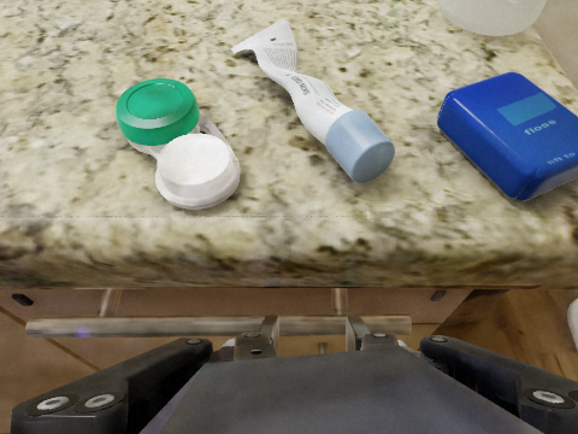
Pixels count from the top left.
Depth of the green round cap at (143, 119) from the viewer (inches)?
Answer: Approximately 5.9 inches
Does the white tube at (275, 37) or the point at (393, 189) sit farther from the camera?
Answer: The white tube at (275, 37)
Along the viewing direction, how far away is the point at (101, 194) (inches)?
Answer: Approximately 5.9 inches
Which is closer to where the photo was taken from, the point at (515, 300) or the point at (252, 88)?
Answer: The point at (252, 88)
Tell me how far it is between the white tube at (275, 37) and the green round cap at (143, 119). Give it in inches.
Answer: Approximately 3.5 inches
Measured from the camera, is the point at (260, 207) farther than the point at (145, 376)?
Answer: Yes
Depth estimate for the point at (133, 316), please. Give it in inches.
Answer: Approximately 8.1 inches
How far apart, point to point, are the point at (133, 316) and the point at (260, 207) (inches)?
Answer: Approximately 4.3 inches
